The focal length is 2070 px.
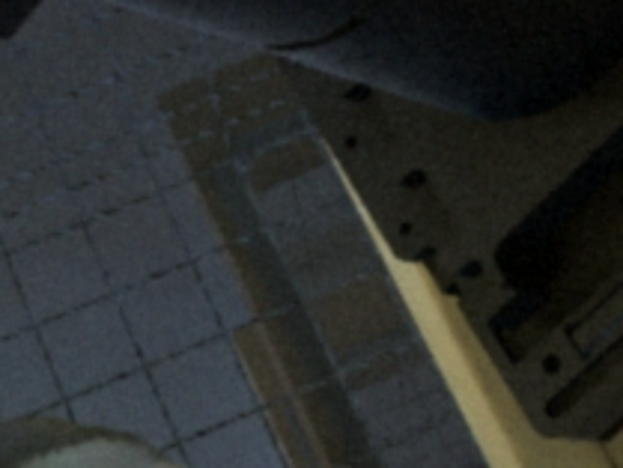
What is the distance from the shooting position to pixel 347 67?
29.8 centimetres

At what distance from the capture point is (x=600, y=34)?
0.311m

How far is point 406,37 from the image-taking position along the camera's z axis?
0.947 feet

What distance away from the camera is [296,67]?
1.204 feet

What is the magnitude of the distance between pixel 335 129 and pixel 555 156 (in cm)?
5.0

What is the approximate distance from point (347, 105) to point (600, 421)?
0.070m

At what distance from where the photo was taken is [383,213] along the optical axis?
1.150ft

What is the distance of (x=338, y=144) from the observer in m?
0.359

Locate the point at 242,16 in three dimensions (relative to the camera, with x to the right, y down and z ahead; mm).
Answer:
(-9, -28, 273)

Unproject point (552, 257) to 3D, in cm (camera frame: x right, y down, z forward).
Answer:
(4.0, 0.4, 34.4)

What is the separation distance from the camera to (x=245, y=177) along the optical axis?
814 mm

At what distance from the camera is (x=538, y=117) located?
12.87 inches

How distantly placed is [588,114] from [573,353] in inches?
1.61

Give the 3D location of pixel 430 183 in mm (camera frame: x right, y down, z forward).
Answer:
(19, -8, 338)

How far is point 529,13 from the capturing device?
29.7 centimetres
